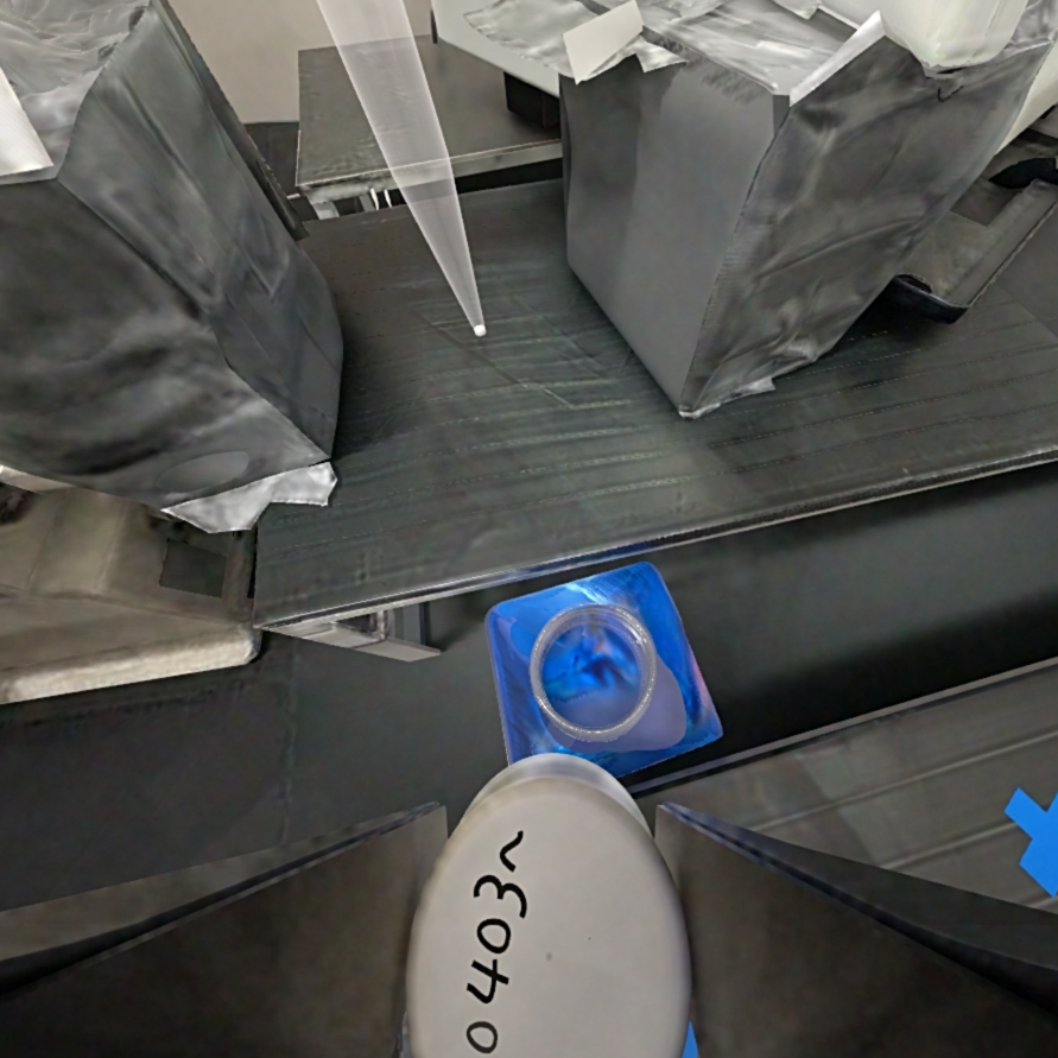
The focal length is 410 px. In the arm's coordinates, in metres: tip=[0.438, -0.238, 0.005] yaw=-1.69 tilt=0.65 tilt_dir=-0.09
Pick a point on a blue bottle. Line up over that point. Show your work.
Blue bottle: at (553, 673)
Going straight down, the gripper lands at: (556, 773)
Gap right in the picture ≈ -0.002 m
Gap up in the picture ≈ 0.029 m
Picture right, in the arm's axes = (cos(yaw), sin(yaw)) = (cos(-1.69), sin(-1.69)) = (-0.119, -0.993)
Picture up, in the arm's axes = (-sin(yaw), cos(yaw)) = (0.993, -0.119)
Move = gap right × picture right + gap up × picture up = -0.002 × (-0.119, -0.993) + 0.029 × (0.993, -0.119) = (0.029, -0.001) m
Target = tip + move = (0.438, -0.238) + (0.029, -0.001) = (0.467, -0.239) m
Distance to move = √(0.029² + (-0.001)²) = 0.029 m
Lined up before moving (within 0.02 m)? 0.029 ≥ 0.02, so no
